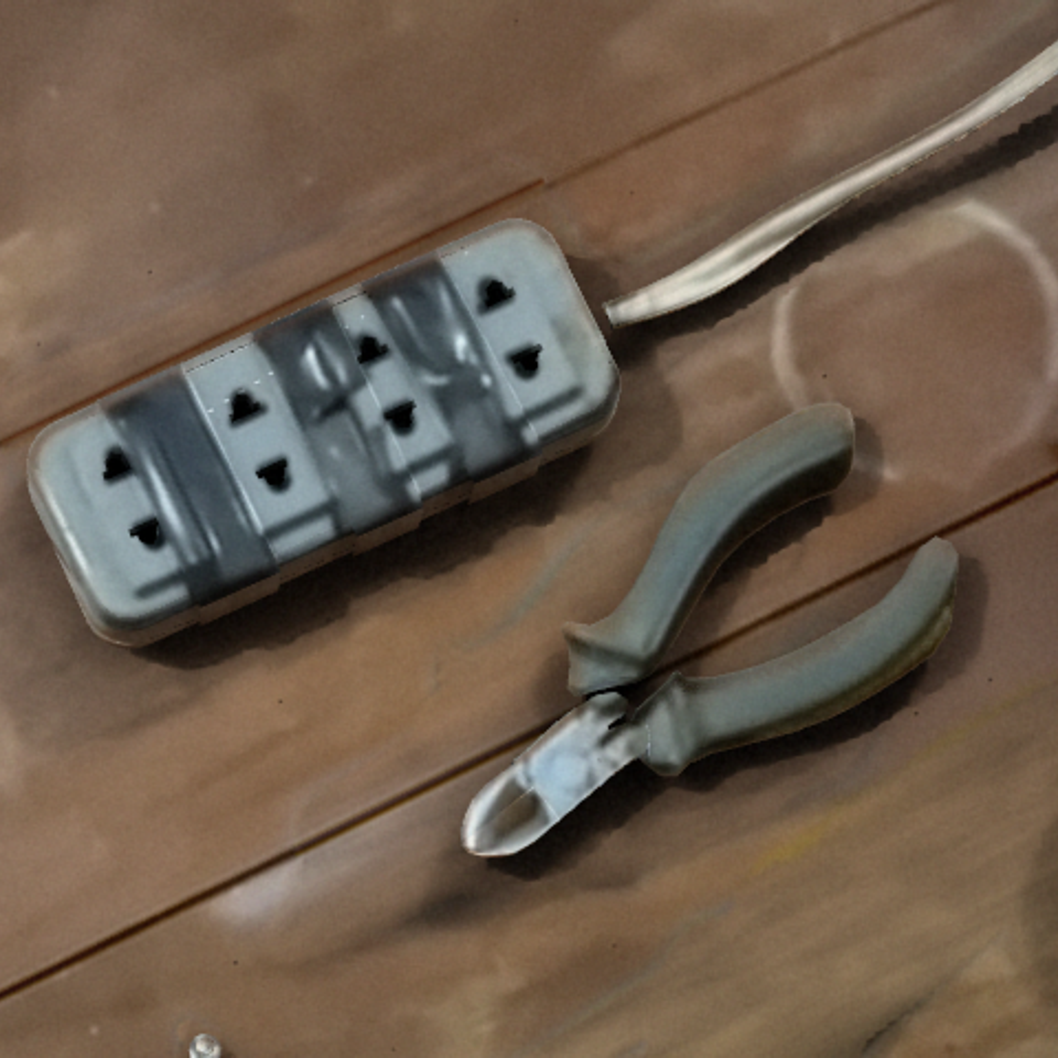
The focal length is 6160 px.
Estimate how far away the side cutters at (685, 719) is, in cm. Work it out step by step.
Actual size ~ 11.9 cm
Edges: (463, 824), (956, 592)
Size in the image = sqrt((956 - 463)**2 + (824 - 592)**2) = 545 px
Distance from the camera = focal length * actual size / size in the image = 6160 * 11.9 / 545 = 134.5 cm
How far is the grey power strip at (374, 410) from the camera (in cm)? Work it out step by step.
Actual size ~ 12.7 cm
Edges: (57, 554), (590, 313)
Size in the image = sqrt((590 - 57)**2 + (554 - 313)**2) = 585 px
Distance from the camera = focal length * actual size / size in the image = 6160 * 12.7 / 585 = 133.7 cm
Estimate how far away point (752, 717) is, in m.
1.338
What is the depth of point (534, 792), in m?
1.334
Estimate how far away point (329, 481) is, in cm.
132.8
